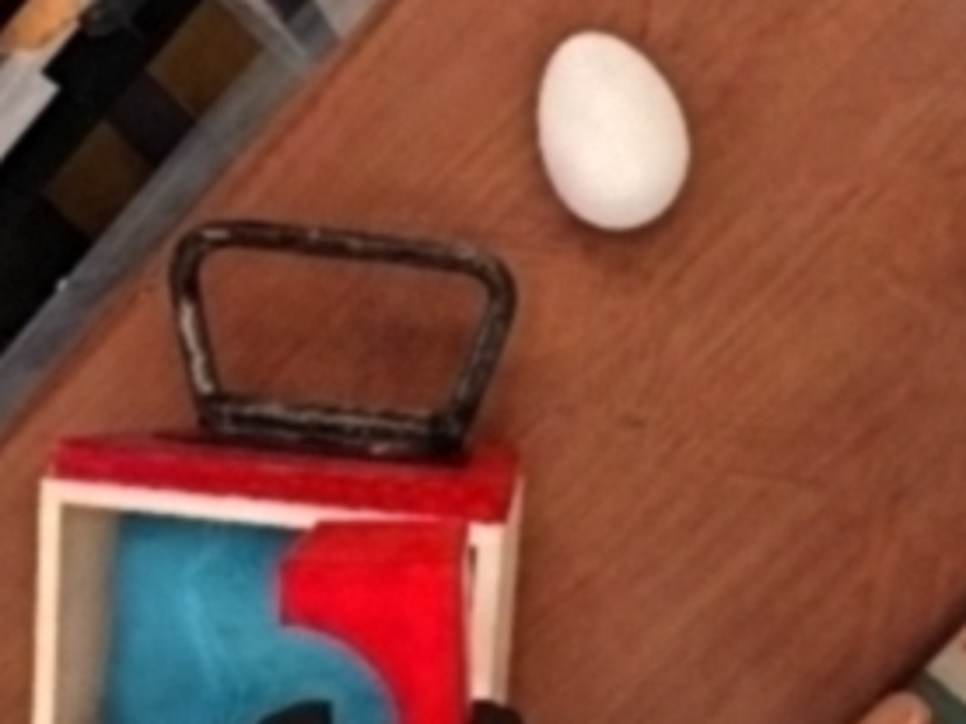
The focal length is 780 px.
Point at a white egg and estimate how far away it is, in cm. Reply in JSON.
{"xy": [586, 148], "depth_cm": 21.7}
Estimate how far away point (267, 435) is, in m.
0.217
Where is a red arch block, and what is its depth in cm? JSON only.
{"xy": [379, 606], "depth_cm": 12.1}
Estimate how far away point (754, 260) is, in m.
0.254
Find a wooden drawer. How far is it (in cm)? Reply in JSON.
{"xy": [236, 470], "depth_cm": 18.4}
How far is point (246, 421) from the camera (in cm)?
22.0
